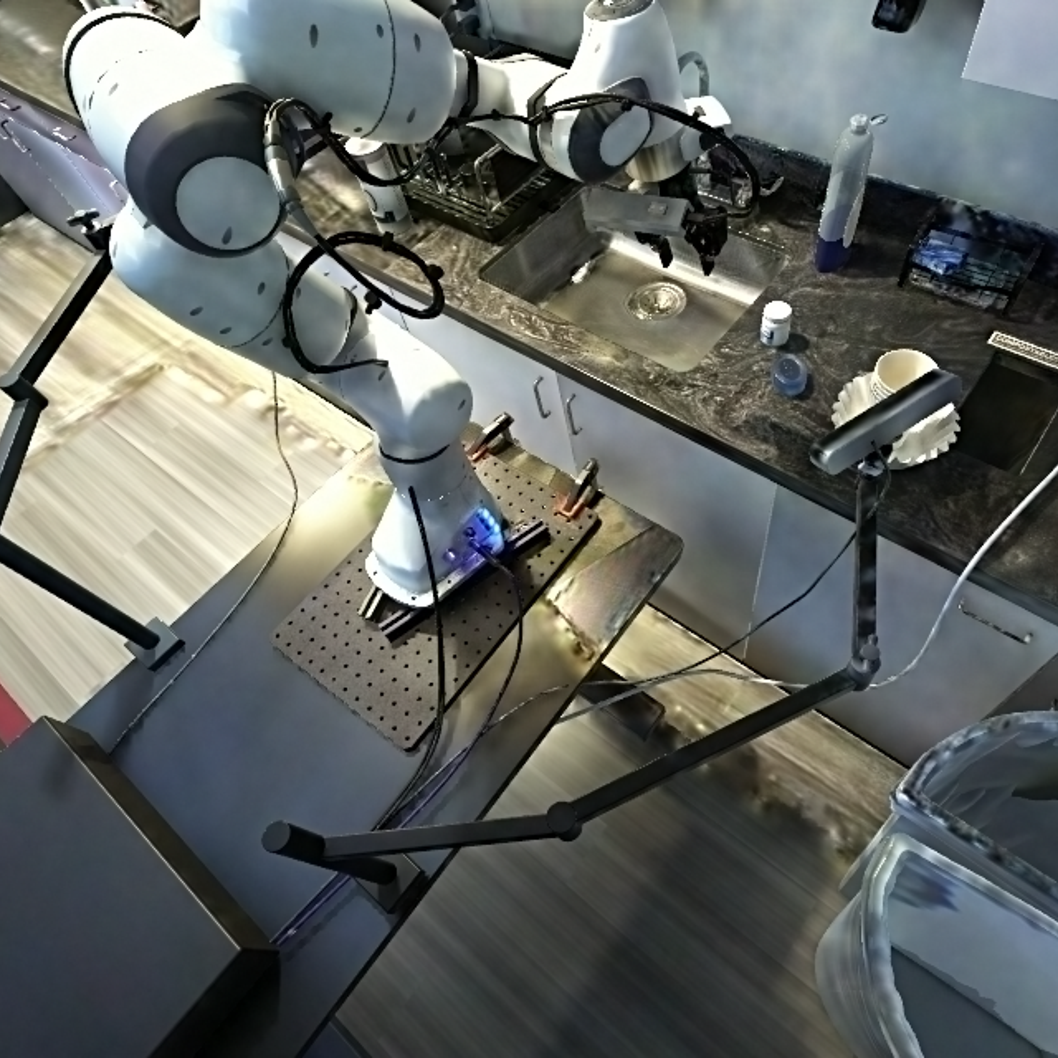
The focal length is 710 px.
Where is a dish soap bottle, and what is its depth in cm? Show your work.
Pixel: (843, 210)
Edge pixels: (828, 272), (857, 132)
Apparent size = √((857 − 828)² + (272 − 132)²) = 143 px
Real size ≈ 23.8 cm
Distance = focal length × real size ÷ apparent size = 710 × 23.8 ÷ 143 = 118.2 cm
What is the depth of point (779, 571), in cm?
134.8
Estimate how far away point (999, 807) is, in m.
1.232
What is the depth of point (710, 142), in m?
0.817
